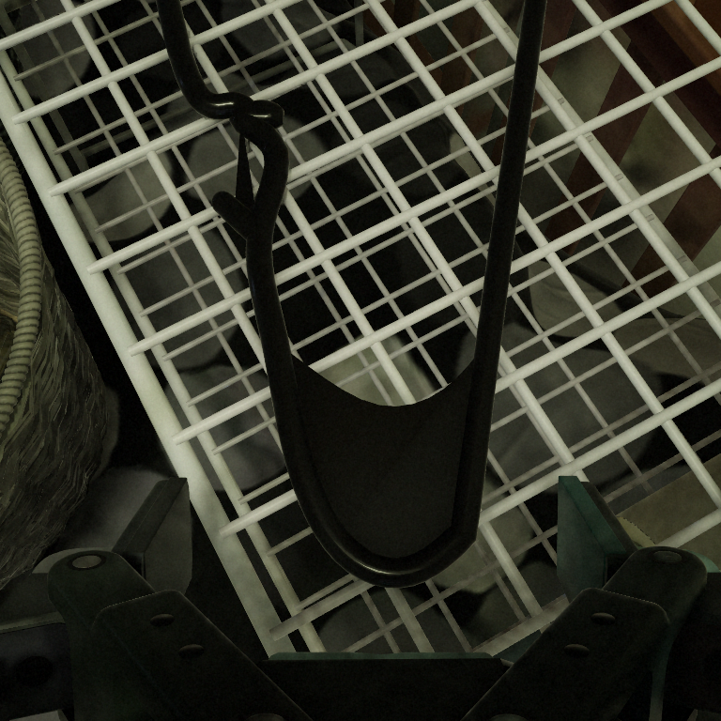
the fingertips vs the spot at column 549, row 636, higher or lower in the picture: Higher.
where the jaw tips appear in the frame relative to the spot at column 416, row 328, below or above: Below.
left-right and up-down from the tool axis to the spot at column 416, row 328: 1.2 in right; 1.6 in down.
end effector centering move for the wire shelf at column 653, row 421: 2.8 in right; 0.3 in up.
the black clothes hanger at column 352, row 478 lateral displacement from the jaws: 0.2 in left.
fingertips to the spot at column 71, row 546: 7.2 in left; 6.5 in down; 13.3 in forward.
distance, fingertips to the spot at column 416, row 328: 16.0 in.
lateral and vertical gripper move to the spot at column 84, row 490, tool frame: 6.8 in left; 5.1 in down.
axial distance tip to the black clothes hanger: 0.9 in.
